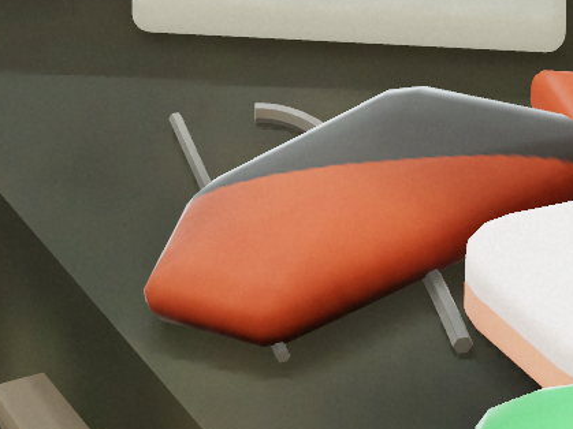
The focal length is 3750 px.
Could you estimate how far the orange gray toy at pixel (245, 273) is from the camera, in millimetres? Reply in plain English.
The camera is separated from the orange gray toy at pixel (245, 273) by 527 mm.
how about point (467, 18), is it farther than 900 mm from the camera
No
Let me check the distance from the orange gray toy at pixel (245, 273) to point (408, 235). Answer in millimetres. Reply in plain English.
The distance separating the orange gray toy at pixel (245, 273) and point (408, 235) is roughly 26 mm.
